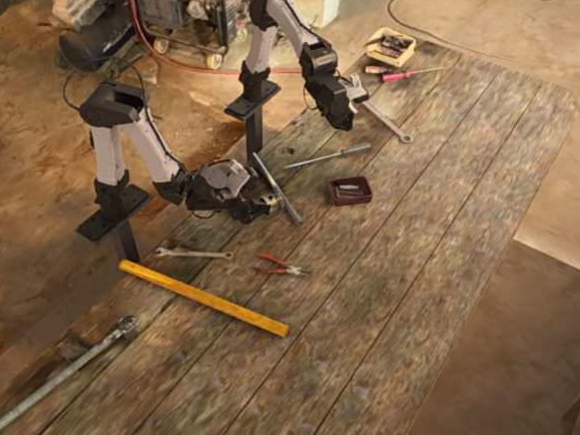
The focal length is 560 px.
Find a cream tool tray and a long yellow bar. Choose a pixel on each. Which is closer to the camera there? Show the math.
Cream tool tray: at (382, 33), depth ~ 206.1 cm
Long yellow bar: at (212, 299), depth ~ 128.4 cm
Compare the depths: 128.4 < 206.1
Closer to the camera: long yellow bar
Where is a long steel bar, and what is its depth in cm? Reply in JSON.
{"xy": [257, 160], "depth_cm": 161.8}
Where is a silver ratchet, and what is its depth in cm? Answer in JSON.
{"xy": [130, 324], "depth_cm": 121.9}
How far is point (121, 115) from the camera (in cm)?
116.4
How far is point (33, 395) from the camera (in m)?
1.115
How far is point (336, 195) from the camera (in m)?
1.535
